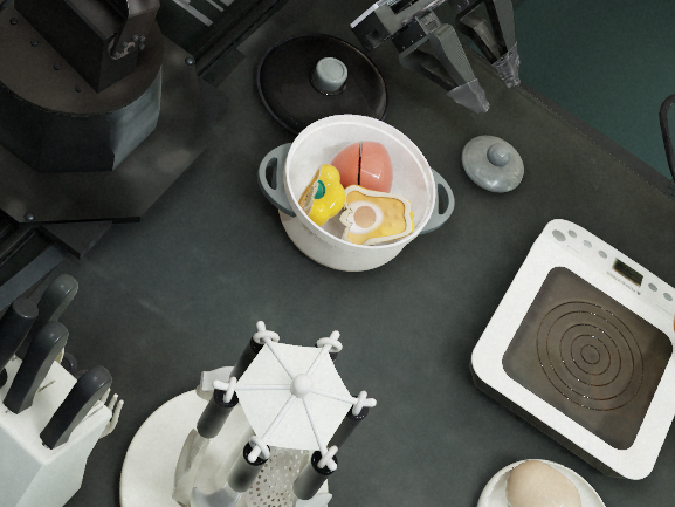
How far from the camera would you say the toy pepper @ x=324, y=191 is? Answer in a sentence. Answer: I'd say 73.5 centimetres.
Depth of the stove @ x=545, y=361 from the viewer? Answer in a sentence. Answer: It's roughly 74.6 centimetres from the lens.
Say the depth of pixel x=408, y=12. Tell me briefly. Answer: Looks like 75.6 centimetres.
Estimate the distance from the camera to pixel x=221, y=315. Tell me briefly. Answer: Looks like 72.9 centimetres.
